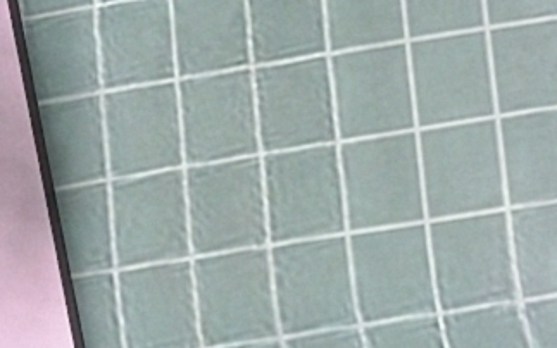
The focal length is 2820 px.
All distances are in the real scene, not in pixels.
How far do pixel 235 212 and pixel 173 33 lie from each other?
10.3 centimetres

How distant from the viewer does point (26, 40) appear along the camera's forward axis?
1.45 m

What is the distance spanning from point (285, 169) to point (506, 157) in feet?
0.36

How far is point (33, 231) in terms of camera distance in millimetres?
1415

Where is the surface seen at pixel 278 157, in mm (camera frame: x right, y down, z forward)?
(0, -8, 1407)

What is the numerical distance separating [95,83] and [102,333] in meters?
0.13

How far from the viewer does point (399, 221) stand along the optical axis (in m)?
1.39

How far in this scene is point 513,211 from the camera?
137.5 cm

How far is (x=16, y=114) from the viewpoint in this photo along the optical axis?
1437mm

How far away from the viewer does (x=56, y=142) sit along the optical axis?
1.43 metres

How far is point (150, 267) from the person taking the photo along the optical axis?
140.1 cm

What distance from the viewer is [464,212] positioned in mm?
1380

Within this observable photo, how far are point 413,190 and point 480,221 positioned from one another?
3.7cm

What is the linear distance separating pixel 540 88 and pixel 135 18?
0.699 ft

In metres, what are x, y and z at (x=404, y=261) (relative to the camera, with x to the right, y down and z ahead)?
(0.062, 0.043, 1.378)

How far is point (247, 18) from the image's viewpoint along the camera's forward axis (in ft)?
4.70

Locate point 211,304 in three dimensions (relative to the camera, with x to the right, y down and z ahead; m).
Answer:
(-0.033, 0.064, 1.389)

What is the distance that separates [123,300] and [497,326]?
7.36 inches
